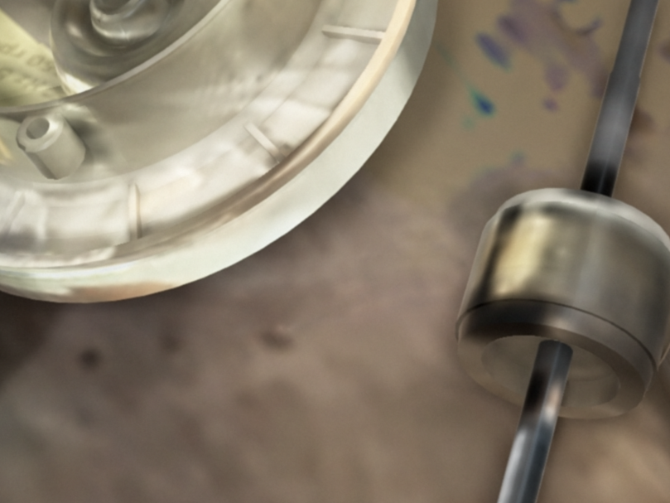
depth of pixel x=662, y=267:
31 cm
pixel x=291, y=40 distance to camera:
30 cm
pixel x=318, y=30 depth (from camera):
31 cm
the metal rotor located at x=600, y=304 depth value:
30 cm
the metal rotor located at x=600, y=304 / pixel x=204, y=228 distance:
7 cm
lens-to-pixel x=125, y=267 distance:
30 cm
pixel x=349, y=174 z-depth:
30 cm
